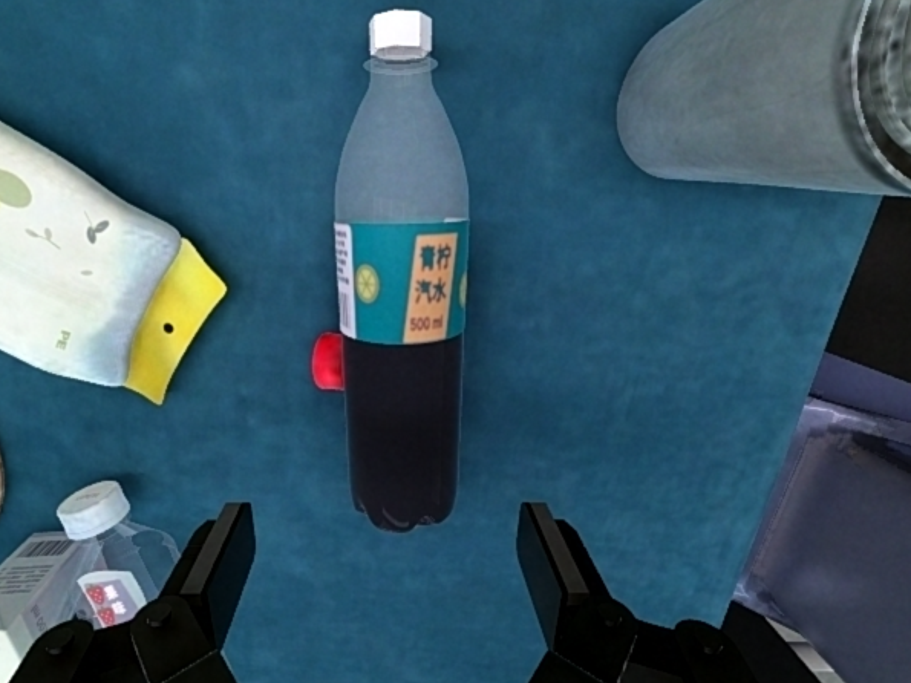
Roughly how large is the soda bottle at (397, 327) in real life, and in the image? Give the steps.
Actual span ≈ 22.9 cm
Edge pixels: (389, 531), (410, 11)
Span in pixels = sqrt((410 - 389)^2 + (531 - 11)^2) = 520 px
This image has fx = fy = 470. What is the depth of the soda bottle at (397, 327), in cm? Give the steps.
Distance = focal length * actual span / span in pixels = 470 * 22.9 / 520 = 20.7 cm
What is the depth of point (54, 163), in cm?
21.3
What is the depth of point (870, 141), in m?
0.114
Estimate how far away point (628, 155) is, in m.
0.237
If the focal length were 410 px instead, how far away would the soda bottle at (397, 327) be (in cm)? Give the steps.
Distance = focal length * actual span / span in pixels = 410 * 22.9 / 520 = 18.1 cm
